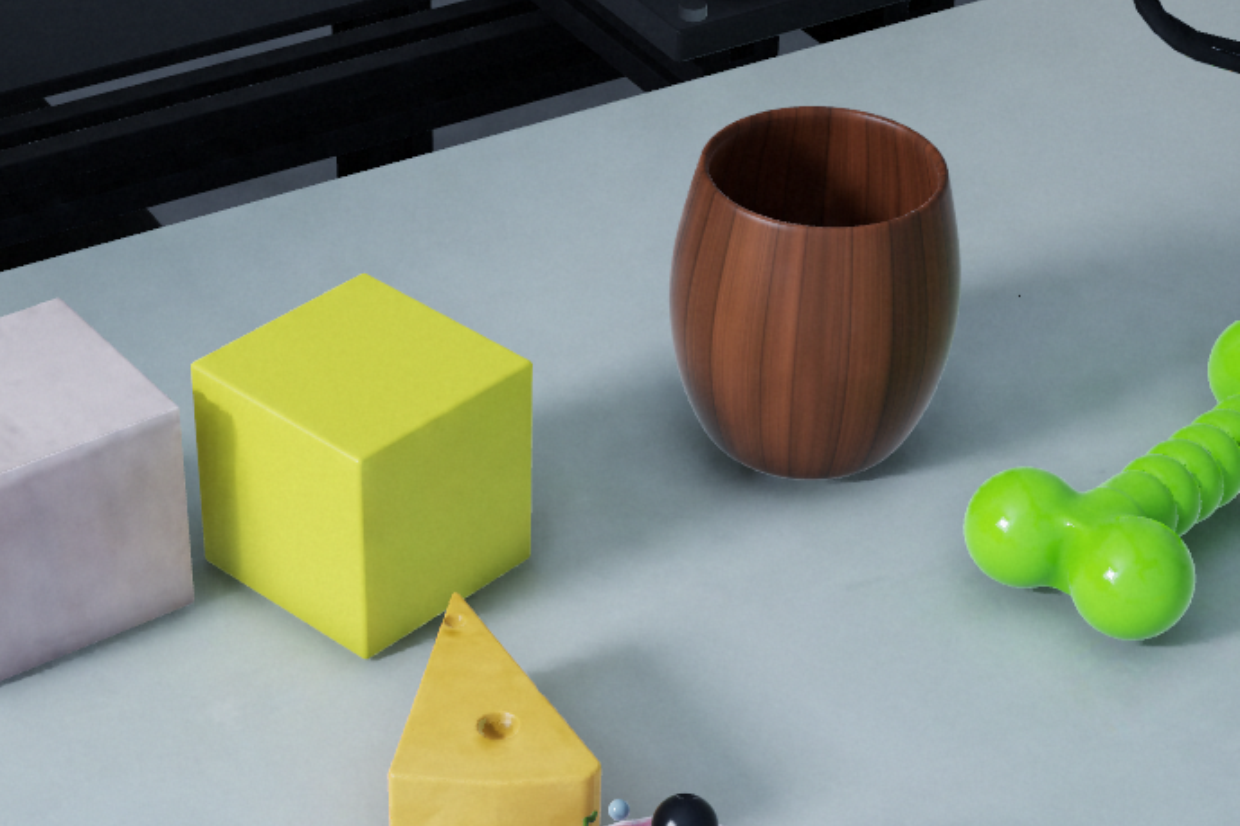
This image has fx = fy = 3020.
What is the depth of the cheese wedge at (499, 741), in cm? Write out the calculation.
Actual size ≈ 4.0 cm
Opposite edges: (399, 741), (583, 741)
Apparent size = 583 − 399 = 184 px
Distance = focal length × actual size / apparent size = 3020 × 4.0 / 184 = 65.7 cm
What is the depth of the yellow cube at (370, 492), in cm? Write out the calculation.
Actual size ≈ 9.6 cm
Opposite edges: (354, 277), (382, 649)
Apparent size = √((382 − 354)² + (649 − 277)²) = 373 px
Distance = focal length × actual size / apparent size = 3020 × 9.6 / 373 = 77.7 cm
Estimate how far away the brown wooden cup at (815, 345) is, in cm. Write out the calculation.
Actual size ≈ 9.8 cm
Opposite edges: (815, 106), (815, 480)
Apparent size = 480 − 106 = 374 px
Distance = focal length × actual size / apparent size = 3020 × 9.8 / 374 = 79.1 cm
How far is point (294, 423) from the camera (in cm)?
71.3
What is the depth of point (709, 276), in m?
0.763
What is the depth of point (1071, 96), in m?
0.967
